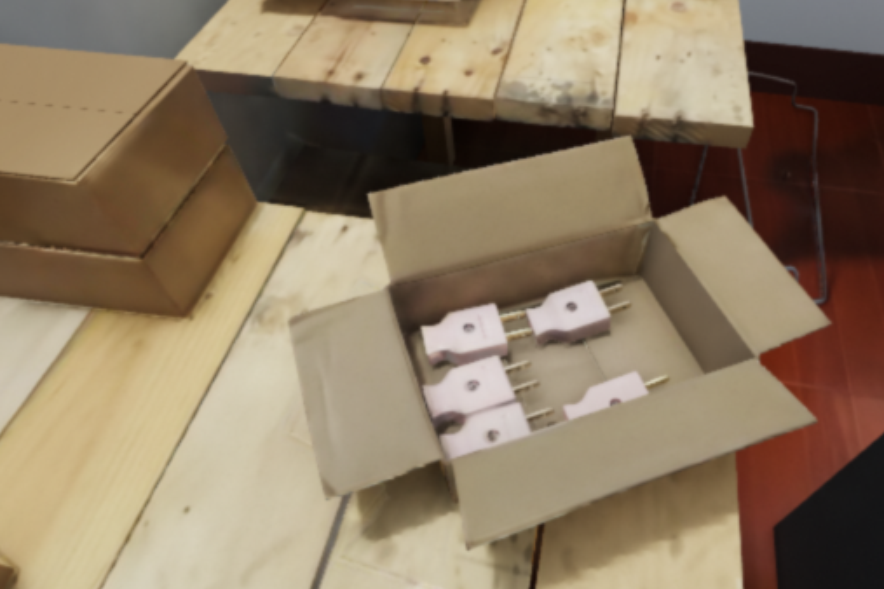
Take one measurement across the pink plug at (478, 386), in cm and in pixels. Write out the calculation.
Real size ≈ 2.7 cm
Endpoints: (469, 364), (489, 411)
Size in the image = √((489 - 469)² + (411 - 364)²) = 51 px
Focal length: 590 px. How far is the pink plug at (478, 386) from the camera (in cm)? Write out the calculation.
Depth = focal length · real size / size in the image = 590 · 2.7 / 51 = 31.2 cm
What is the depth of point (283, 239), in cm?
38.7
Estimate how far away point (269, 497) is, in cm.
28.5
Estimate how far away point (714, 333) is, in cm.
30.0
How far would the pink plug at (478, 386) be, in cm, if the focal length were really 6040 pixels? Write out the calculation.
Depth = focal length · real size / size in the image = 6040 · 2.7 / 51 = 319.8 cm
